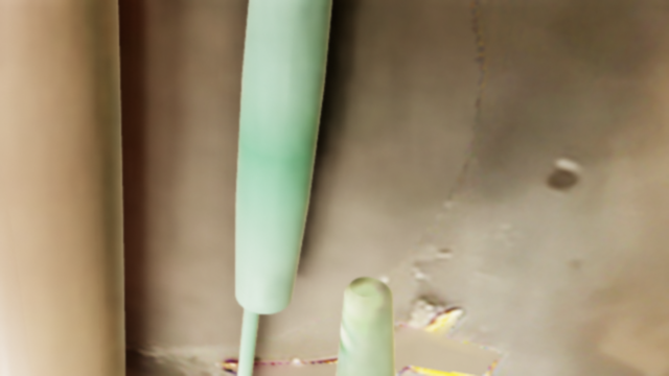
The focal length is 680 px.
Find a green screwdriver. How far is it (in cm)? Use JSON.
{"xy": [271, 68], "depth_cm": 12.2}
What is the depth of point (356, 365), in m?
0.096
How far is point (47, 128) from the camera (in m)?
0.117
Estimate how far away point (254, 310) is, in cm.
15.8
